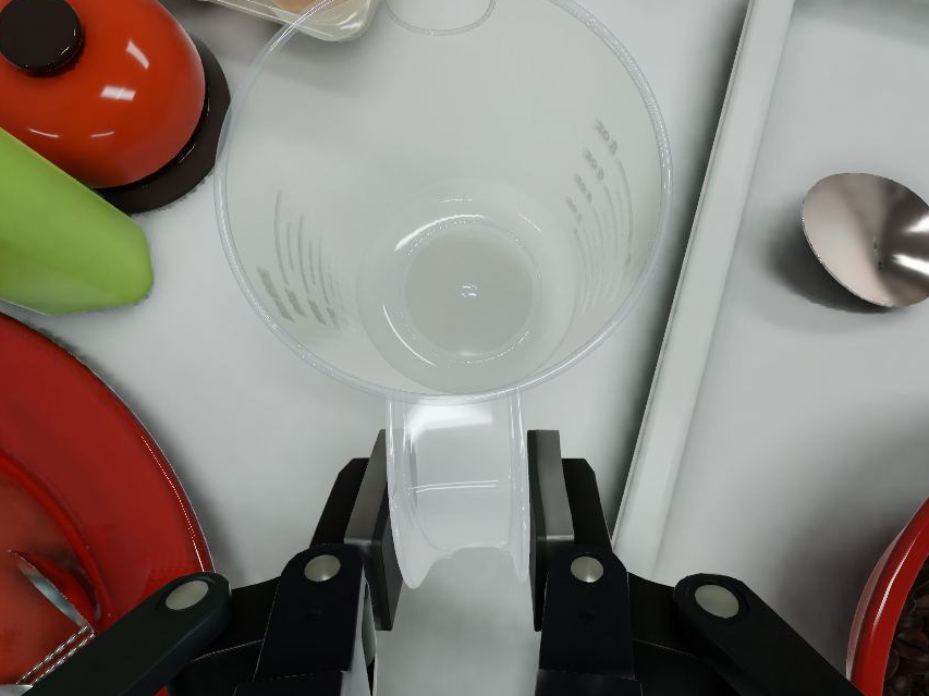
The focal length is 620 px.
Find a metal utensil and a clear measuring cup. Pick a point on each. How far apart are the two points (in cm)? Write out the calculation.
Metal utensil: pixel (46, 582), depth ≈ 18.9 cm
Clear measuring cup: pixel (465, 195), depth ≈ 19.4 cm
Difference in the image plane ≈ 17.6 cm
Depth difference = 19.4 − 18.9 = 0.5 cm
Straight-line distance = √(difference in the image plane² + depth difference²) = √(17.6² + 0.5²) = 17.6 cm
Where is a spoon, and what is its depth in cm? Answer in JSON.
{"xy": [869, 220], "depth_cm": 19.8}
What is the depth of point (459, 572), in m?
0.20
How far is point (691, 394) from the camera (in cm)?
17.2
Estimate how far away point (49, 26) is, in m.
0.17
